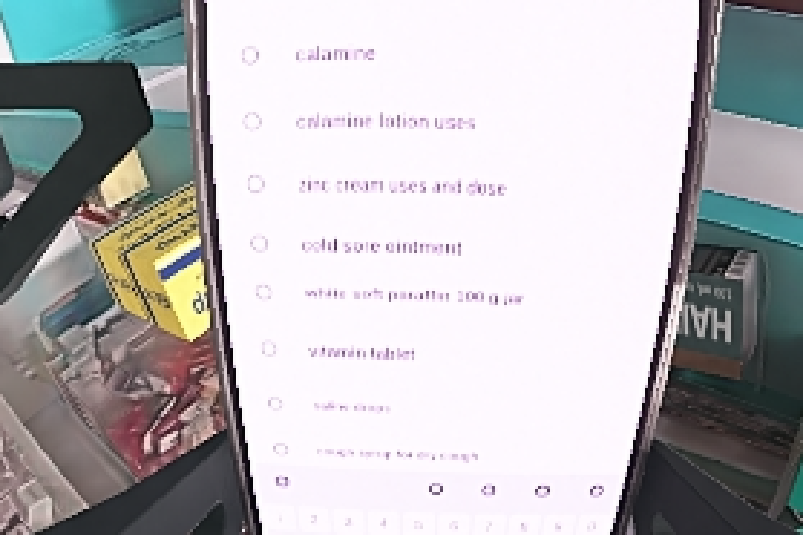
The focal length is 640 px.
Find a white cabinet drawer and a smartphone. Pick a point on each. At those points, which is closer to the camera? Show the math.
White cabinet drawer: at (790, 182), depth ≈ 36.8 cm
Smartphone: at (392, 21), depth ≈ 7.8 cm
Compare the depths: 7.8 < 36.8
Closer to the camera: smartphone
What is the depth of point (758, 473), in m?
0.348
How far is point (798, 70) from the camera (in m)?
0.589
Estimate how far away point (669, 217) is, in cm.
9.0
